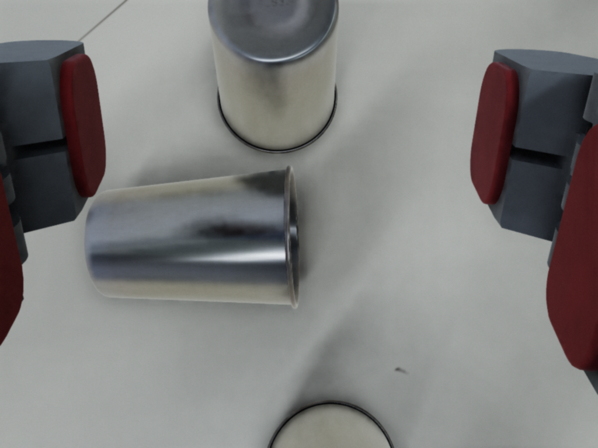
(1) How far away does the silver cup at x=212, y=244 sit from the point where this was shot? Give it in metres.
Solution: ~0.196 metres
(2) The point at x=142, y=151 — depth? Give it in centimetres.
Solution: ~25.7 centimetres
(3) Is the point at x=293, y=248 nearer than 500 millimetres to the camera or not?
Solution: Yes
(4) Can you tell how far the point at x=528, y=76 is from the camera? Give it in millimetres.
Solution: ~102 millimetres
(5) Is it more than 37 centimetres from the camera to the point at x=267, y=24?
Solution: No
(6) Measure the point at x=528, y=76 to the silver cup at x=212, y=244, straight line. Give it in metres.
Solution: ~0.128 metres
